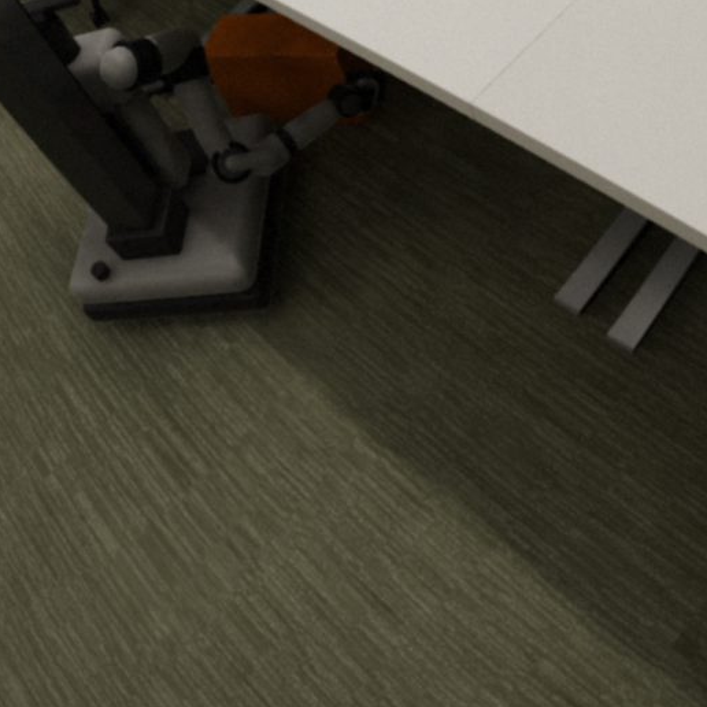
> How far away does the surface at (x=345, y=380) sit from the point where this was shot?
1.69 m
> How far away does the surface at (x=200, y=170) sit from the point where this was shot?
1.81 m
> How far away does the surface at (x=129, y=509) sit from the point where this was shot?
1.72 m
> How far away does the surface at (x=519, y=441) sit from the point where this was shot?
1.52 m
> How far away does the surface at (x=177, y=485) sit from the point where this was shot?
1.71 m
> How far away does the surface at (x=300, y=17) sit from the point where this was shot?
1.00 m
